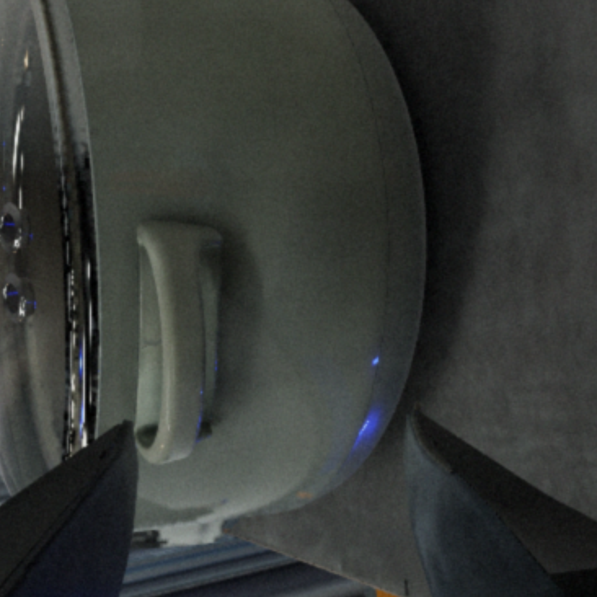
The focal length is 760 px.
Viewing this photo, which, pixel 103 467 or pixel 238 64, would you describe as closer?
pixel 103 467

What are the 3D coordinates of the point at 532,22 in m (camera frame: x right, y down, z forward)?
(0.074, -0.087, 0.242)

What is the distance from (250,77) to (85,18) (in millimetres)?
52

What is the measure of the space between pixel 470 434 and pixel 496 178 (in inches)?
3.65

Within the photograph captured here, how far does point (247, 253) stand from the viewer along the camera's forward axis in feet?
0.767

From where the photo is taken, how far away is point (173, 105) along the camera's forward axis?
0.230 metres

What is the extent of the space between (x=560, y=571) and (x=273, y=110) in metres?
0.189

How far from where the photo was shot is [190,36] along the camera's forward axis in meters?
0.242

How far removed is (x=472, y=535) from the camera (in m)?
0.098

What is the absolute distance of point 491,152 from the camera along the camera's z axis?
0.858ft

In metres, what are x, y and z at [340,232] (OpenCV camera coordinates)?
(0.013, -0.021, 0.246)

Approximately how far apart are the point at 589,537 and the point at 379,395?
0.186m

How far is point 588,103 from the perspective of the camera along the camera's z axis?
0.736 ft

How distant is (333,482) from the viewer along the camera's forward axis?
300 millimetres

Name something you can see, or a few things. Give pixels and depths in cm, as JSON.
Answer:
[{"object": "green steamer", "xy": [188, 204], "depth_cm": 22.6}]

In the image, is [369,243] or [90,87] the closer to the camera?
[90,87]

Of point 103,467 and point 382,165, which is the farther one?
point 382,165

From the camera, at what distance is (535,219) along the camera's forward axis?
245 mm
